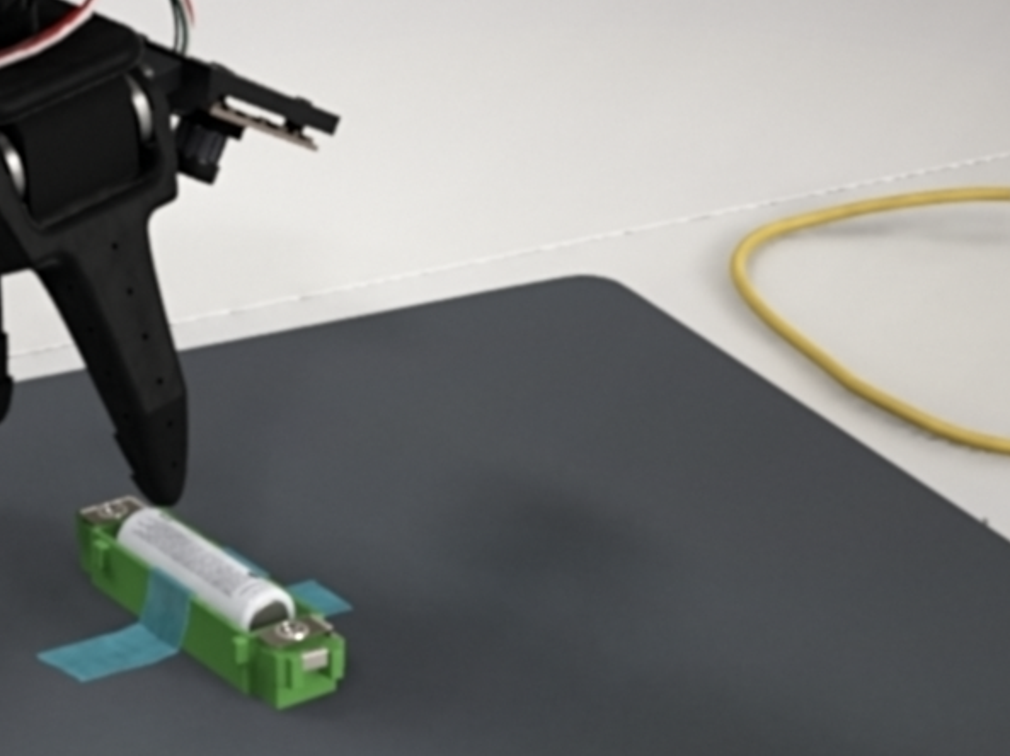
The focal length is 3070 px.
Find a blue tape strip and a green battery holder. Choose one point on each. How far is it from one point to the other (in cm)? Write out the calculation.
Blue tape strip: pixel (157, 613), depth ≈ 66.7 cm
Green battery holder: pixel (290, 661), depth ≈ 63.3 cm
Offset in the image plane ≈ 2.9 cm
Depth offset = 66.7 − 63.3 = 3.4 cm
Straight-line distance = √(offset in the image plane² + depth offset²) = √(2.9² + 3.4²) = 4.5 cm
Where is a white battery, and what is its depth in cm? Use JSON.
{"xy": [220, 578], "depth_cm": 65.6}
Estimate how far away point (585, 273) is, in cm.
86.6
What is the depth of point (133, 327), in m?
0.63
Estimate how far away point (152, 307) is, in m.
0.63
